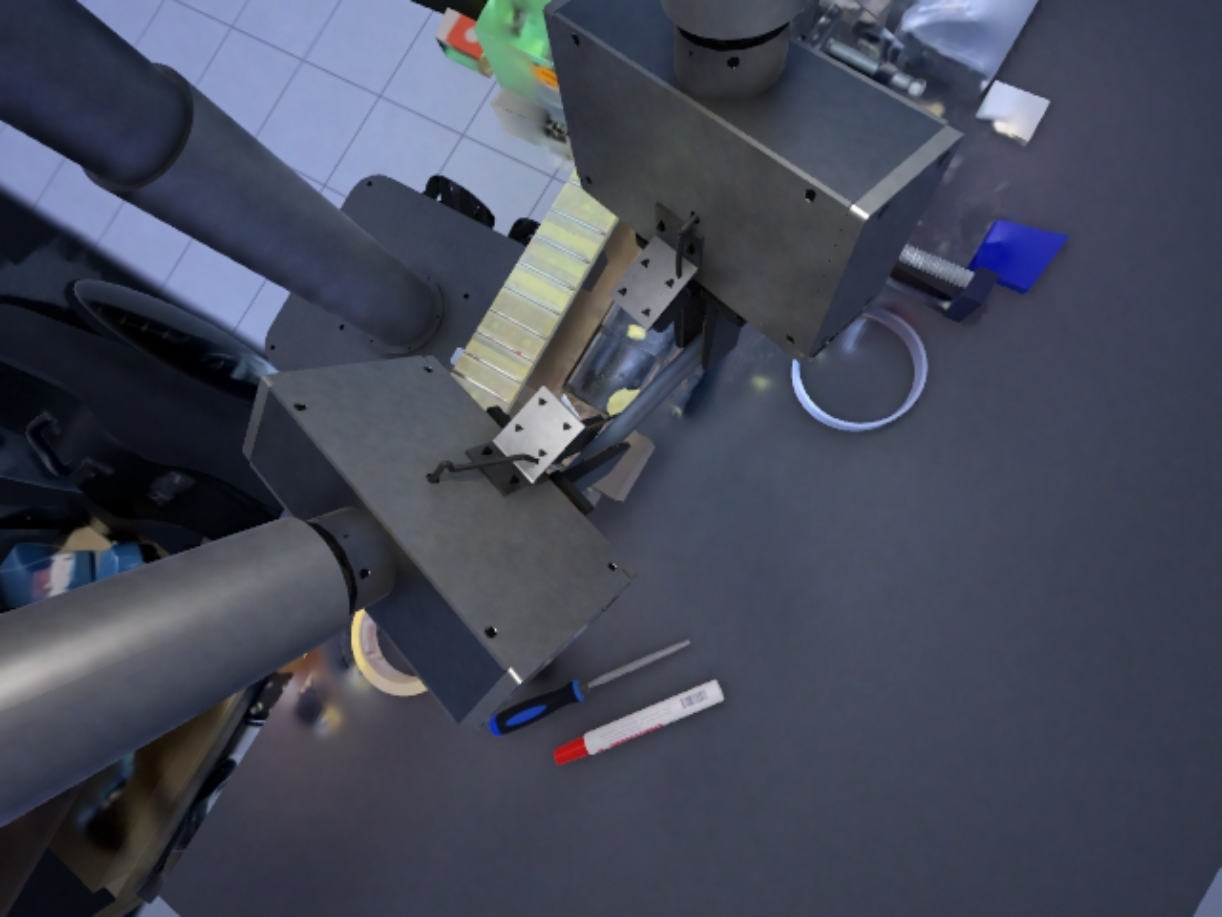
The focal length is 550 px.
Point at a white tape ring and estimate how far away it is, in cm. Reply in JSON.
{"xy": [896, 327], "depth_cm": 45.0}
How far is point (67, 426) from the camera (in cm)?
97.3
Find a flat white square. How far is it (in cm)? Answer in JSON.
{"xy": [1009, 121], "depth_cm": 45.5}
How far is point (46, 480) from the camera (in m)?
1.00
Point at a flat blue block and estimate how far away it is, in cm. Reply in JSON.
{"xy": [1012, 251], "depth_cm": 44.1}
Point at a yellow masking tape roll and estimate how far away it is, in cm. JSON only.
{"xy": [359, 627], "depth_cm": 48.5}
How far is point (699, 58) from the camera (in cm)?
16.6
